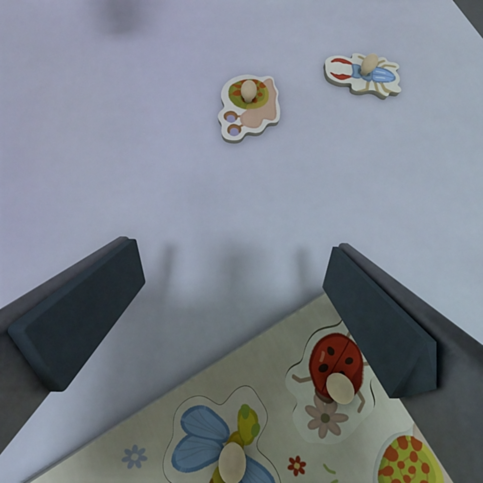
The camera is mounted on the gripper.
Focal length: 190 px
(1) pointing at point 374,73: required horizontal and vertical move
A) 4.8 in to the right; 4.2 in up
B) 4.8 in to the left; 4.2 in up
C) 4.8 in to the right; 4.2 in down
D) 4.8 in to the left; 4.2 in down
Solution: A) 4.8 in to the right; 4.2 in up
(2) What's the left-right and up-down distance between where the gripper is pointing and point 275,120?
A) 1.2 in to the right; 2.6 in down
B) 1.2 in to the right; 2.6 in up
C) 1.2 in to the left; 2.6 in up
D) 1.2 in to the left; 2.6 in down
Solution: B) 1.2 in to the right; 2.6 in up
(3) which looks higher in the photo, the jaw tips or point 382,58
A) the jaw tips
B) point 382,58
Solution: B) point 382,58
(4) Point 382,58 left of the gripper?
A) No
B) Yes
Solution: A) No
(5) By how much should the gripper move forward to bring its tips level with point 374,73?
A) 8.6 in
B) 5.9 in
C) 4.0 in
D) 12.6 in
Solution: B) 5.9 in
